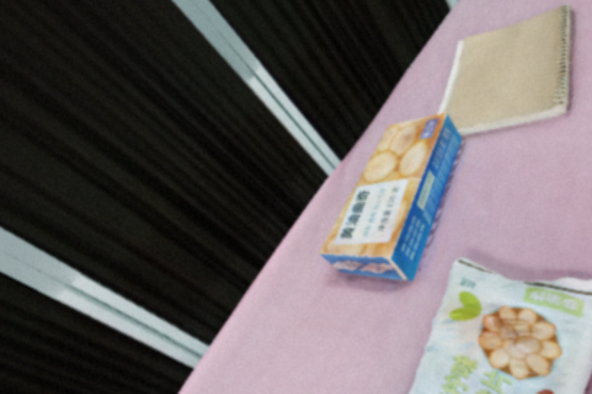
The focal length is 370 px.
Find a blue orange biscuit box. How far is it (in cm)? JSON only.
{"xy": [361, 231], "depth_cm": 40.0}
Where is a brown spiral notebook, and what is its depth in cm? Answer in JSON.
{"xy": [490, 87], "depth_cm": 48.7}
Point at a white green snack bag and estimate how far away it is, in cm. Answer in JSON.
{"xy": [520, 354], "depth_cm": 24.5}
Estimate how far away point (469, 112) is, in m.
0.481
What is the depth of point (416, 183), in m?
0.394
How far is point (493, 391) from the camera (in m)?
0.238
